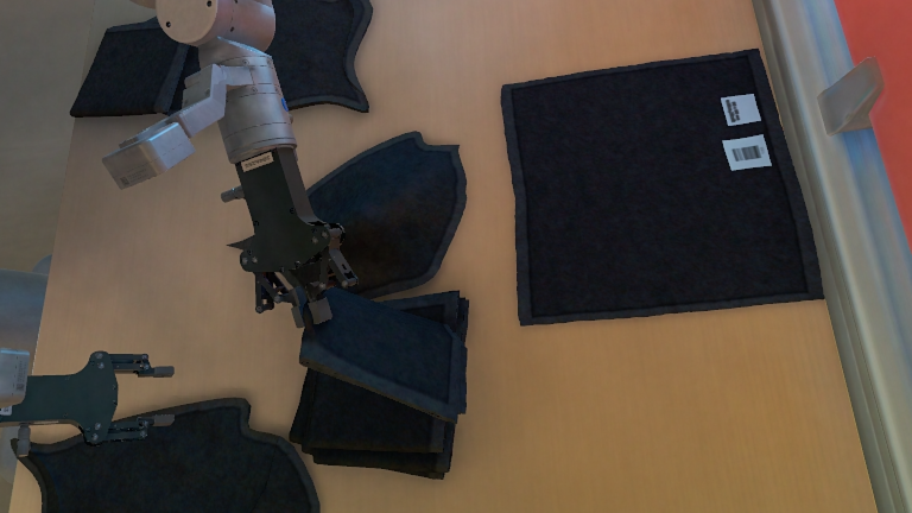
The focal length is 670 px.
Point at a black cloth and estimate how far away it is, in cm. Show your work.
Pixel: (710, 170)
Edge pixels: (515, 200), (796, 173)
Apparent span = √((796 - 515)² + (200 - 173)²) = 282 px
Actual span ≈ 30.9 cm
Distance = focal length · actual span / apparent span = 670 · 30.9 / 282 = 73.4 cm
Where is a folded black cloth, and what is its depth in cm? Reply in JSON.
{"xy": [399, 356], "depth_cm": 59.1}
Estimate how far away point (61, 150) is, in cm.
187.6
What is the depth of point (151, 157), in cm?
41.9
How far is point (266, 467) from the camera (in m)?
0.72
